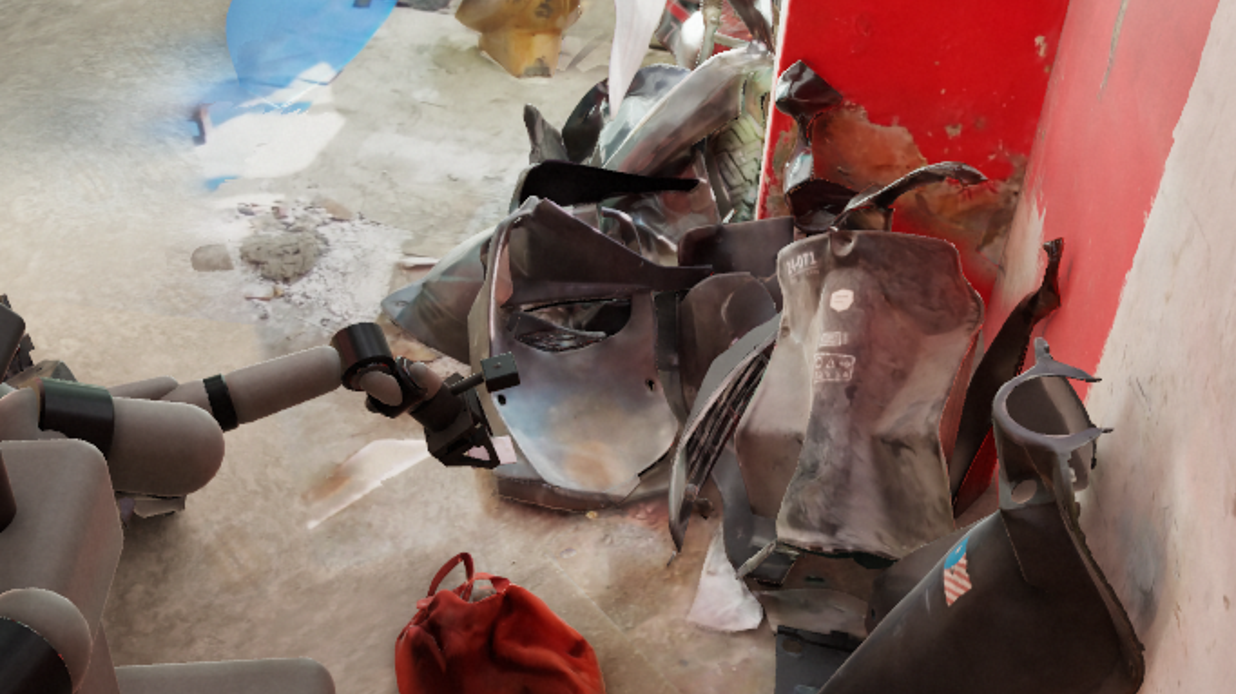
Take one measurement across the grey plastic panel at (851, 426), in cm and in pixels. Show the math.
Physical size ≈ 42.6 cm
Opposite edges: (833, 558), (880, 230)
Size in the image = √((880 - 833)² + (558 - 230)²) = 331 px
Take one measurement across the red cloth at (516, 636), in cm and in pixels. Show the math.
Physical size ≈ 22.3 cm
Opposite edges: (398, 636), (583, 636)
Size in the image = 583 - 398 = 185 px
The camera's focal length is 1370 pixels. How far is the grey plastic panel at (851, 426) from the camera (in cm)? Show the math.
Depth = focal length × physical size / size in the image = 1370 × 42.6 / 331 = 176.3 cm
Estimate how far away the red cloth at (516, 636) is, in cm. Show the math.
Depth = focal length × physical size / size in the image = 1370 × 22.3 / 185 = 165.1 cm
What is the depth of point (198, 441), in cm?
121.4
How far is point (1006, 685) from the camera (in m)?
1.393
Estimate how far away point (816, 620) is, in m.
1.781
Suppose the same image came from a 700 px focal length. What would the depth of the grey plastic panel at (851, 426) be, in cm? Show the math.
Depth = focal length × physical size / size in the image = 700 × 42.6 / 331 = 90.1 cm
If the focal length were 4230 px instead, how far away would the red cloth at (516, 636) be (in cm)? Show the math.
Depth = focal length × physical size / size in the image = 4230 × 22.3 / 185 = 509.9 cm
